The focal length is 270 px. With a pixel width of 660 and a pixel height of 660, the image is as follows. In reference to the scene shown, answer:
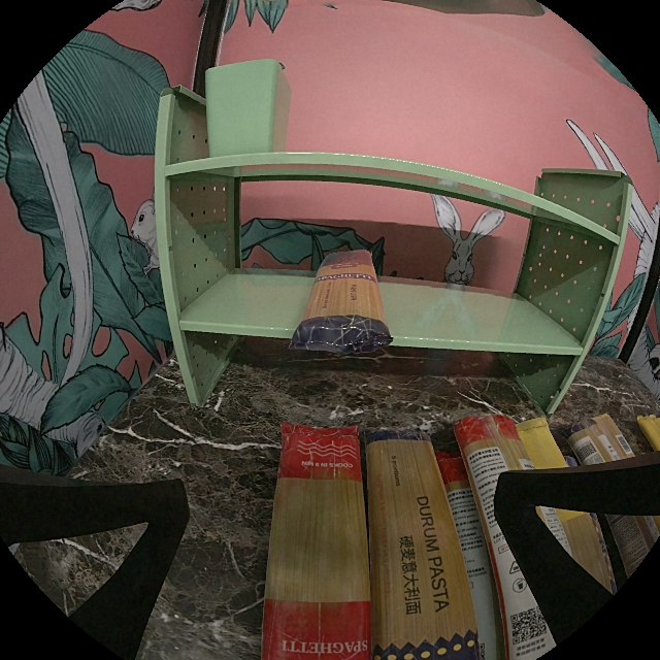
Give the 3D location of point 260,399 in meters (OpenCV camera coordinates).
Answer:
(-0.090, 0.090, 0.330)

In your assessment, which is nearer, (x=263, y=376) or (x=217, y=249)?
(x=217, y=249)

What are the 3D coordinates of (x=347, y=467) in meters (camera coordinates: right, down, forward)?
(0.015, 0.119, 0.211)

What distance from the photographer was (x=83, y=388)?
0.822ft

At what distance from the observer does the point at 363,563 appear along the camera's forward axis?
0.438ft

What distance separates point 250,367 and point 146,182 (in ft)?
1.164

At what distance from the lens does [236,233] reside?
385 millimetres

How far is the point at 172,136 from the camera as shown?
175 mm

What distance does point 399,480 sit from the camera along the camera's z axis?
8.04 inches

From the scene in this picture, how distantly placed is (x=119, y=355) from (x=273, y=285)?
273mm

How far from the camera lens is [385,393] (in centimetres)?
35.5

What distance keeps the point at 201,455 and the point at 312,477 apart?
13.0cm

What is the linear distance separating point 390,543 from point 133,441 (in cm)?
28.9

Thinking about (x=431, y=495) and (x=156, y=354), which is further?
(x=156, y=354)

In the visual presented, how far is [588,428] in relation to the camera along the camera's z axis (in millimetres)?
217

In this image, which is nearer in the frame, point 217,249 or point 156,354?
point 217,249

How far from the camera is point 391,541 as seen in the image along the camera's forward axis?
5.95 inches
